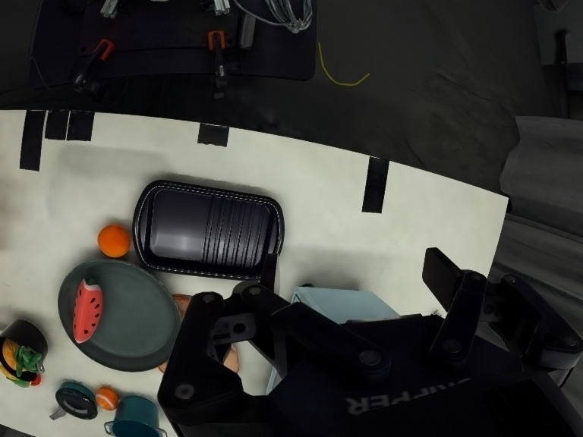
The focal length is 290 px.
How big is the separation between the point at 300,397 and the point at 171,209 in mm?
445

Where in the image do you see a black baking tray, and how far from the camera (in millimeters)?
[178,211], 460 millimeters

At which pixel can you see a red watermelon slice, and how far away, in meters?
[85, 316], 0.388 meters

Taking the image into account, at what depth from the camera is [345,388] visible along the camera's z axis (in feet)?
0.217

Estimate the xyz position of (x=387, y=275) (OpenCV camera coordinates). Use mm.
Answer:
(220, 131, 627)

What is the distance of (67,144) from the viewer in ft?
1.228

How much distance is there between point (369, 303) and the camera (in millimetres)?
513

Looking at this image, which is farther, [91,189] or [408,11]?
[408,11]

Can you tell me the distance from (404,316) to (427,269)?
6.7 cm

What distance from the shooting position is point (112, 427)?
430 millimetres

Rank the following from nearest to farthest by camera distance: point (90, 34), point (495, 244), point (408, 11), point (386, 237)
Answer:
point (90, 34) < point (386, 237) < point (495, 244) < point (408, 11)

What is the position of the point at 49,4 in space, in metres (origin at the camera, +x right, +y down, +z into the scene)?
(-0.487, -0.432, 0.313)

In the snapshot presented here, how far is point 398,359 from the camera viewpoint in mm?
75

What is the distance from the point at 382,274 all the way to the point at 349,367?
592 mm

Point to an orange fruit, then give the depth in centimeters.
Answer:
(115,247), 39.7 centimeters

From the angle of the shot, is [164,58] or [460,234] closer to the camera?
[164,58]

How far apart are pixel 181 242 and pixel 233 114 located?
2.851 ft

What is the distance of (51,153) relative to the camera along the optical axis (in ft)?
1.204

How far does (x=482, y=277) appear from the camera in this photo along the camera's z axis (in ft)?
0.359

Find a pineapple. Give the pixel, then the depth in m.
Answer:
(20, 358), 0.318 m

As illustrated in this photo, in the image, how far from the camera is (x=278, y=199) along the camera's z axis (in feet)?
1.673
